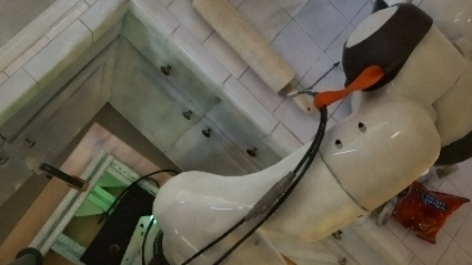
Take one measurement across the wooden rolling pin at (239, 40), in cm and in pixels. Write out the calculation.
True size: about 5.8 cm
Opposite edges: (232, 48), (252, 28)
Apparent size = sqrt((252 - 232)^2 + (48 - 28)^2) = 28 px
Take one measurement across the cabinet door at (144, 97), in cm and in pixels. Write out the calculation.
True size: about 29.8 cm
Opposite edges: (116, 69), (183, 134)
Apparent size = sqrt((183 - 116)^2 + (134 - 69)^2) = 93 px
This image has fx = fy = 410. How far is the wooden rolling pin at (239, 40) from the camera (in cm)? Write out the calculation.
Depth = focal length * true size / apparent size = 410 * 5.8 / 28 = 84.9 cm
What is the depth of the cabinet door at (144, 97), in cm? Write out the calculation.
Depth = focal length * true size / apparent size = 410 * 29.8 / 93 = 131.4 cm
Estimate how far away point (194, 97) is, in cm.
106.2
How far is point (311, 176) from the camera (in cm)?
46.1
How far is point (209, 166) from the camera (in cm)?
142.0
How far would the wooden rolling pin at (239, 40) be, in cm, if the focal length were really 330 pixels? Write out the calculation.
Depth = focal length * true size / apparent size = 330 * 5.8 / 28 = 68.4 cm
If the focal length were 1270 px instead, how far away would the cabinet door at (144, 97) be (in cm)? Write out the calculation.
Depth = focal length * true size / apparent size = 1270 * 29.8 / 93 = 406.9 cm
